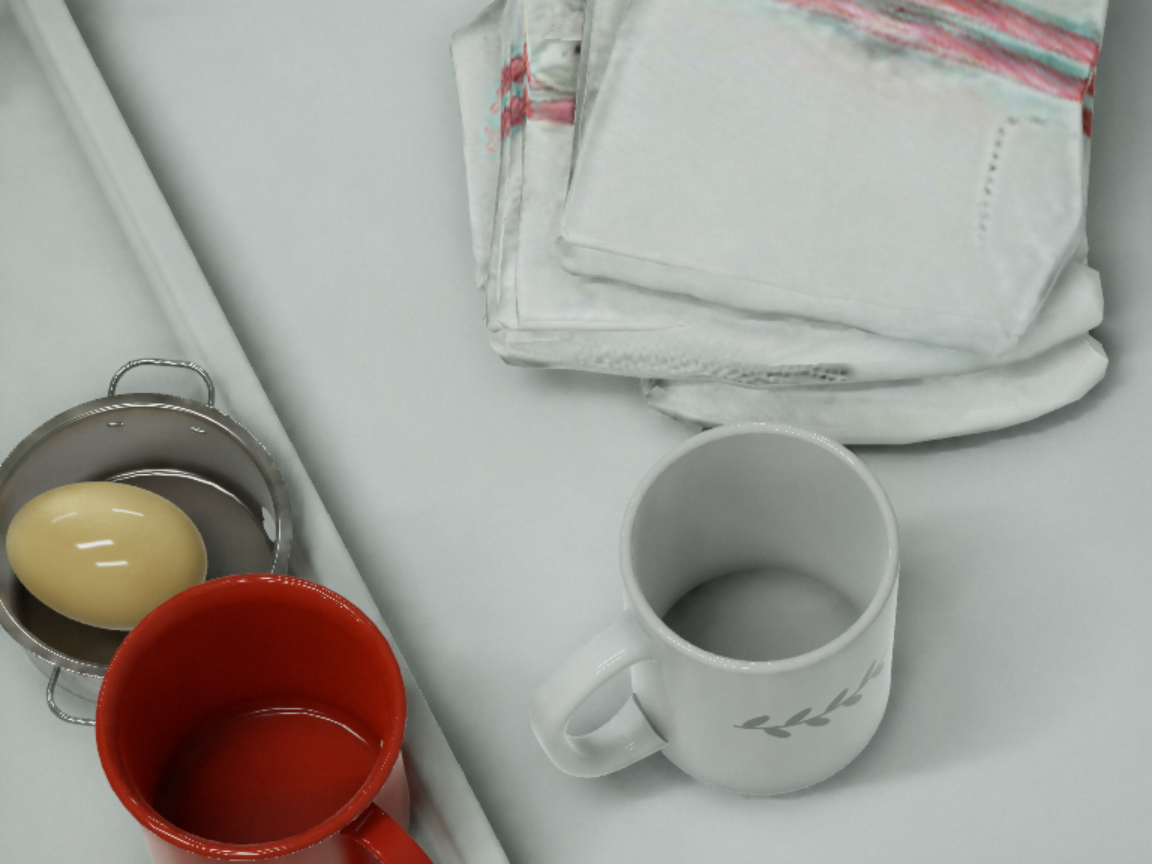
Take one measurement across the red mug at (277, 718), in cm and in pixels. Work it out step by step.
Physical size ≈ 9.1 cm
Opposite edges: (96, 718), (406, 718)
Size in the image = 406 - 96 = 310 px
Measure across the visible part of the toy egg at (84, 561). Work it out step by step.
Physical size ≈ 5.1 cm
Opposite edges: (34, 595), (172, 504)
Size in the image = √((172 - 34)² + (595 - 504)²) = 165 px
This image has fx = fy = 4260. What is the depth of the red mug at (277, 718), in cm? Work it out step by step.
Distance from the camera = focal length × physical size / size in the image = 4260 × 9.1 / 310 = 125.1 cm
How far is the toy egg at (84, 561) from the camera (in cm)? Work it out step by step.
Distance from the camera = focal length × physical size / size in the image = 4260 × 5.1 / 165 = 131.7 cm
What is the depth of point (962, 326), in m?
1.32
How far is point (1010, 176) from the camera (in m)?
1.33
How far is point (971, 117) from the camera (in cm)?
133.6
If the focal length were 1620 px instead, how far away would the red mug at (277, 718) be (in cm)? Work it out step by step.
Distance from the camera = focal length × physical size / size in the image = 1620 × 9.1 / 310 = 47.6 cm
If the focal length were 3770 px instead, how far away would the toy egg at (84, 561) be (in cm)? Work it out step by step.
Distance from the camera = focal length × physical size / size in the image = 3770 × 5.1 / 165 = 116.5 cm
